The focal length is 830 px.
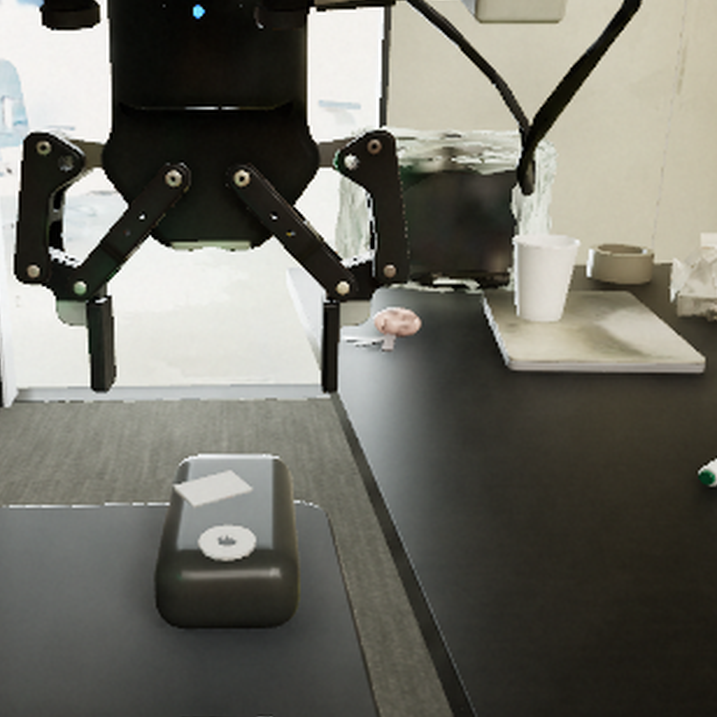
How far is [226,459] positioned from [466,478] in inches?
14.62

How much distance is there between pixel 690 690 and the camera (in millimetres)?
494

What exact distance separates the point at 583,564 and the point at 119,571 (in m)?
0.364

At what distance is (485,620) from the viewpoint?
1.773 feet

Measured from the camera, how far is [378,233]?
0.319 meters

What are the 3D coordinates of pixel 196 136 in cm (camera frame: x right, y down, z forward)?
(-6.1, -8.4, 30.5)

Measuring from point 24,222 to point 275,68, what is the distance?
0.112 meters

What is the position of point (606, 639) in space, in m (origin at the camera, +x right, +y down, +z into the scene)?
(0.148, 0.169, 0.532)

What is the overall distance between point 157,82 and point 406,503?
461 mm

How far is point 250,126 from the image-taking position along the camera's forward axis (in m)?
0.306

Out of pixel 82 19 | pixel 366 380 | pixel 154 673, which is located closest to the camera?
pixel 82 19

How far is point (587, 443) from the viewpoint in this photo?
798 millimetres

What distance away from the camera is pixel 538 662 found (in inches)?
19.96

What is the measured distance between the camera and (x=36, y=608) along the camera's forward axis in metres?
0.327

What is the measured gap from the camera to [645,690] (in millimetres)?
491

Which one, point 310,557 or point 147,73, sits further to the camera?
point 310,557

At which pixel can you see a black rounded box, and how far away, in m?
(233,517), 0.337 m

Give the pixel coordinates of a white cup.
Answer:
(543, 294)

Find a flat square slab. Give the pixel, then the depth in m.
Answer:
[592, 334], 1.064 m

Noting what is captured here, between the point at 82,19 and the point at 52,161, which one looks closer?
the point at 82,19

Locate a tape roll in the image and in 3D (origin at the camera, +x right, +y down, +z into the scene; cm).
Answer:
[606, 259], at (39.5, -16.1, 138.2)
